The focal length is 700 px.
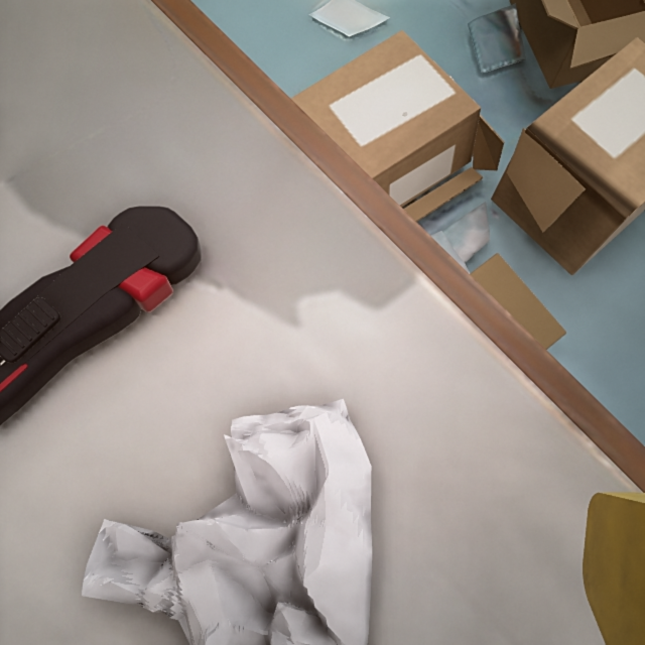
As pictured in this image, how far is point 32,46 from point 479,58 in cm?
100.0

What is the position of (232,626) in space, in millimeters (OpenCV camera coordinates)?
(-32, 107, 246)

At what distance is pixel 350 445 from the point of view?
0.261 meters

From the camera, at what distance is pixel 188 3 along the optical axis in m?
0.355

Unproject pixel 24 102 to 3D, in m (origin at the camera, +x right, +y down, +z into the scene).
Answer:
(-0.143, -0.106, 0.335)

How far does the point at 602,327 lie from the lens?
1.082m

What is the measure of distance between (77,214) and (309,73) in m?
0.979

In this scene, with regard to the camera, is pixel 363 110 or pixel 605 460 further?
pixel 363 110

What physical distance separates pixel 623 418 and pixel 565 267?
0.245 metres

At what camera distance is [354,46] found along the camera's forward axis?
1232 mm

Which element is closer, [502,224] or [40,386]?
[40,386]

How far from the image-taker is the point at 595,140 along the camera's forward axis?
94.2 centimetres

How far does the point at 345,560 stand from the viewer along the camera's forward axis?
242mm

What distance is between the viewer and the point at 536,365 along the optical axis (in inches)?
11.83

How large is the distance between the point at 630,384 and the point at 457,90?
0.513 metres

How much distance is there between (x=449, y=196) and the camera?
1.105 m

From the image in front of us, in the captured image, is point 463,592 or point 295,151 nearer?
point 463,592
